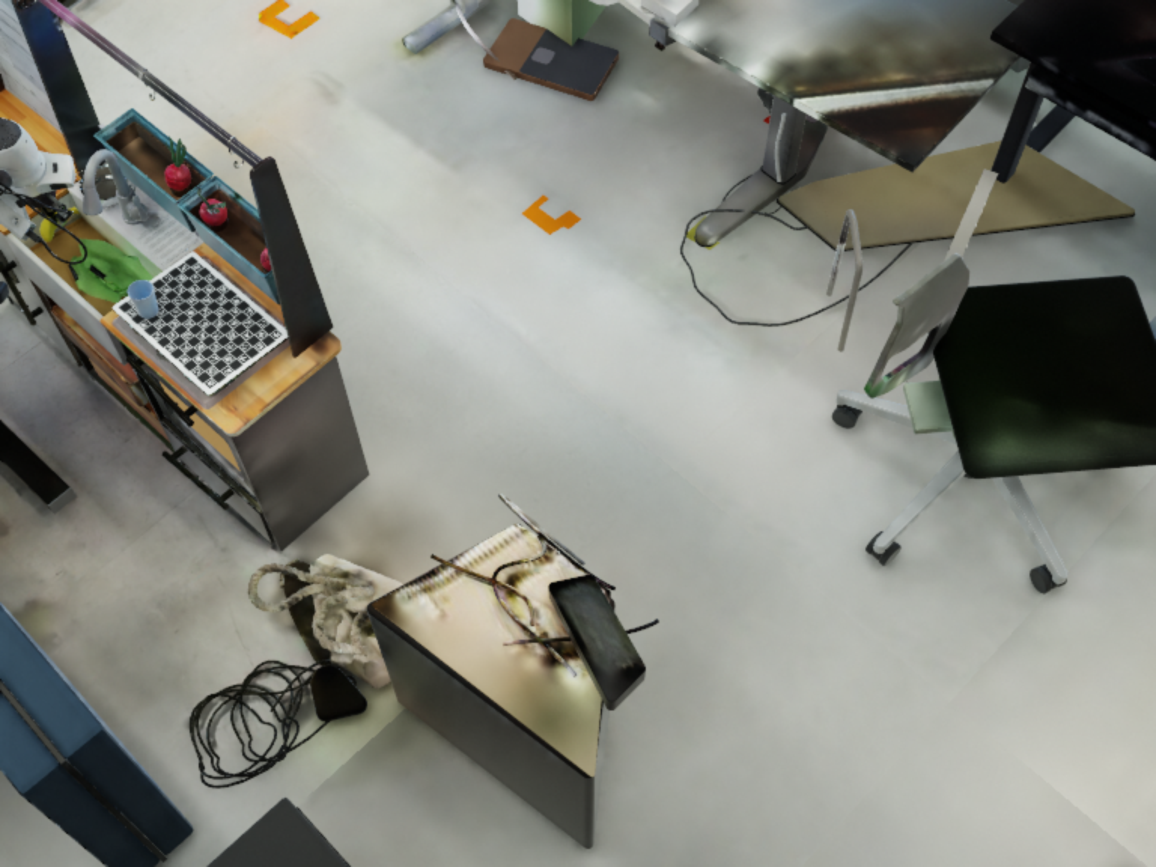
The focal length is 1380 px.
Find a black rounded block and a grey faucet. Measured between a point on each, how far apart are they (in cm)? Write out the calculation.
Black rounded block: at (331, 700), depth ≈ 288.8 cm
Grey faucet: at (89, 197), depth ≈ 268.3 cm
Gap in the image plane ≈ 110.2 cm
Depth gap = 288.8 - 268.3 = 20.5 cm
Distance = √(gap in the image plane² + depth gap²) = √(110.2² + 20.5²) = 112.1 cm
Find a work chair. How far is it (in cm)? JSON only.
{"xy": [992, 360], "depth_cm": 282.6}
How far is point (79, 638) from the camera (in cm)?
299.8
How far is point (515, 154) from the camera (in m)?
3.711
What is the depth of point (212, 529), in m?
3.134
